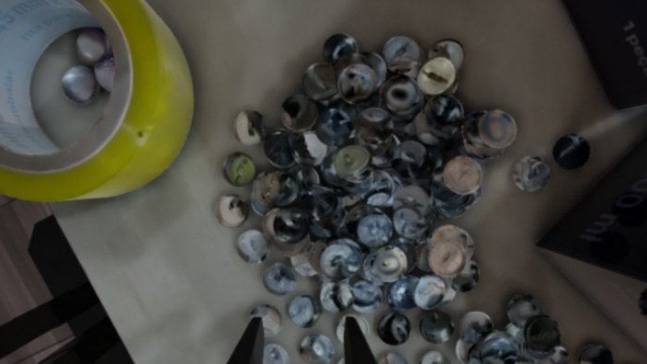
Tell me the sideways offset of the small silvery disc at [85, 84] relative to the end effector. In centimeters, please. 13 left
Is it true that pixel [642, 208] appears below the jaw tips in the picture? no
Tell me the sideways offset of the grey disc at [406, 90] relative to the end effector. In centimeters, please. 5 right
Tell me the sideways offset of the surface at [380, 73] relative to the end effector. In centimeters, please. 4 right
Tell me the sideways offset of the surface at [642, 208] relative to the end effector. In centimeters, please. 16 right
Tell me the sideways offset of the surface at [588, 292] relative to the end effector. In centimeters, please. 16 right
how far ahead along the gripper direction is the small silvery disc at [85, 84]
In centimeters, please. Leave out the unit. 12
